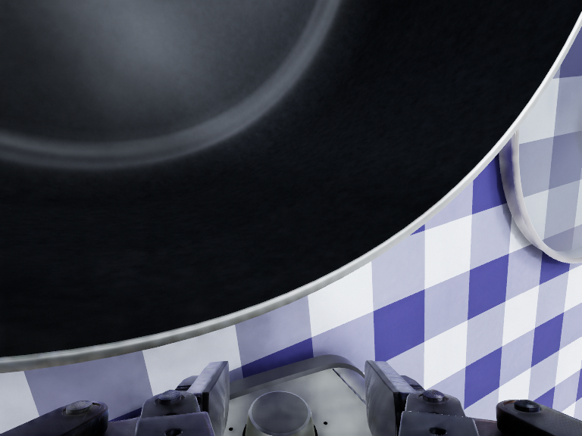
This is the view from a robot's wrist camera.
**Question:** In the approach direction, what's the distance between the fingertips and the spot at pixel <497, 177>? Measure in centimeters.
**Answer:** 12

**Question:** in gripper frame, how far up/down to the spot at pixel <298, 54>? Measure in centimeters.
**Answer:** up: 13

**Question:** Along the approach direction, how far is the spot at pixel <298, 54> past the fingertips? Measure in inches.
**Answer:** 1

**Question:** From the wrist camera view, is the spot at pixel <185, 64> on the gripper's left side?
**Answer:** Yes.

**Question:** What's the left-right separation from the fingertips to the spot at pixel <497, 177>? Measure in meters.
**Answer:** right: 0.14

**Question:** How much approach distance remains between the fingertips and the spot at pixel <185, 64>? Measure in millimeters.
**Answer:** 7

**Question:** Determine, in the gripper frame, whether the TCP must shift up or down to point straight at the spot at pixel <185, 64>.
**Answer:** up

